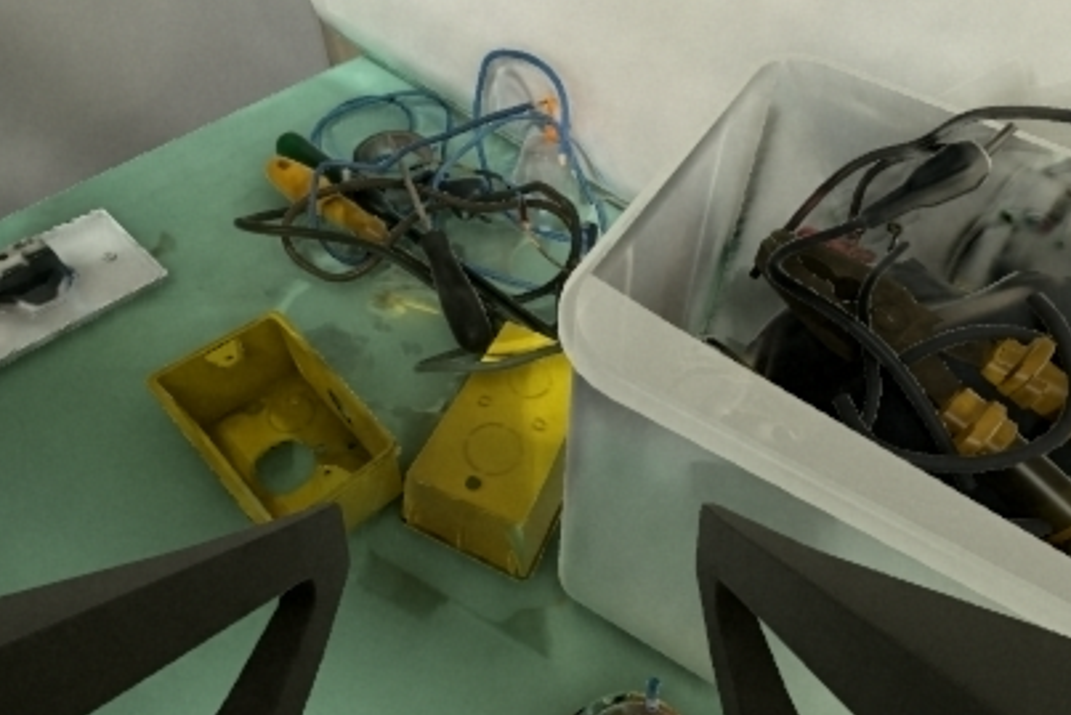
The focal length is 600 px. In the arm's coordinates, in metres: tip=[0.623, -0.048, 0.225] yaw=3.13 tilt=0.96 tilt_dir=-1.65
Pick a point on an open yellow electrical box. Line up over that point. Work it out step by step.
Open yellow electrical box: at (245, 410)
Spot straight below the gripper: (508, 679)
Gap right in the image ≈ -0.146 m
Gap up in the image ≈ 0.127 m
Image right, in the arm's axes = (cos(yaw), sin(yaw)) = (cos(3.13), sin(3.13)) = (-1.000, 0.012)
Image up, in the arm's axes = (-sin(yaw), cos(yaw)) = (-0.012, -1.000)
Move = gap right × image right + gap up × image up = -0.146 × (-1.000, 0.012) + 0.127 × (-0.012, -1.000) = (0.144, -0.129) m
New position = tip + move = (0.623, -0.048) + (0.144, -0.129) = (0.767, -0.177) m
Distance to move = √(0.144² + (-0.129)²) = 0.193 m
Lined up to begin with (within 0.02 m)? 0.193 ≥ 0.02, so no
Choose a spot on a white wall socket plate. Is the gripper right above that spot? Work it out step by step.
White wall socket plate: at (6, 320)
Spot straight below the gripper: (508, 679)
Gap right in the image ≈ -0.287 m
Gap up in the image ≈ 0.177 m
Image right, in the arm's axes = (cos(yaw), sin(yaw)) = (cos(3.13), sin(3.13)) = (-1.000, 0.012)
Image up, in the arm's axes = (-sin(yaw), cos(yaw)) = (-0.012, -1.000)
Move = gap right × image right + gap up × image up = -0.287 × (-1.000, 0.012) + 0.177 × (-0.012, -1.000) = (0.285, -0.180) m
New position = tip + move = (0.623, -0.048) + (0.285, -0.180) = (0.908, -0.228) m
Distance to move = √(0.285² + (-0.180)²) = 0.337 m
Lined up (within 0.02 m)? 0.337 ≥ 0.02, so no
